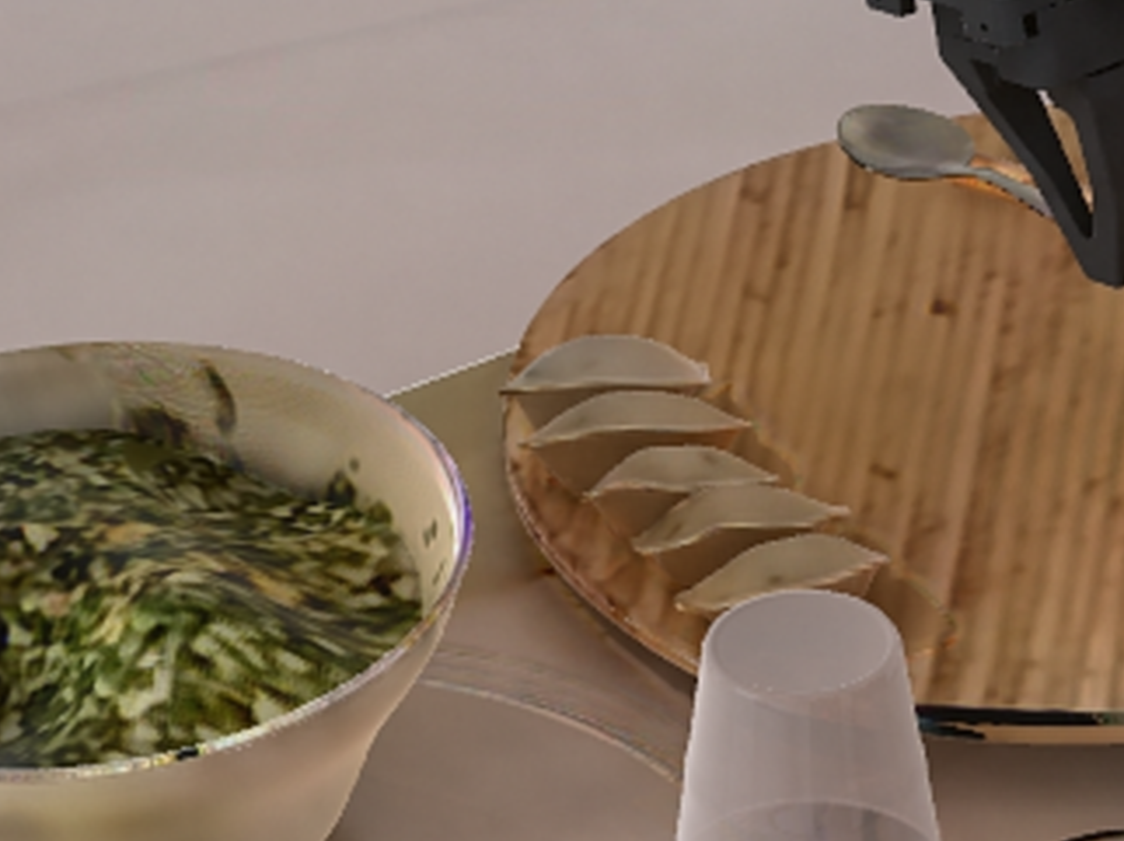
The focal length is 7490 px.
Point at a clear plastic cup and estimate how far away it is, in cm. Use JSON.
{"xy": [766, 696], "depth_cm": 184.1}
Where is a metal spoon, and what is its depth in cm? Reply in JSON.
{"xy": [898, 144], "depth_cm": 208.9}
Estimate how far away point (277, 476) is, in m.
1.96
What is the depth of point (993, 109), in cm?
199.6
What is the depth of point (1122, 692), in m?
1.93
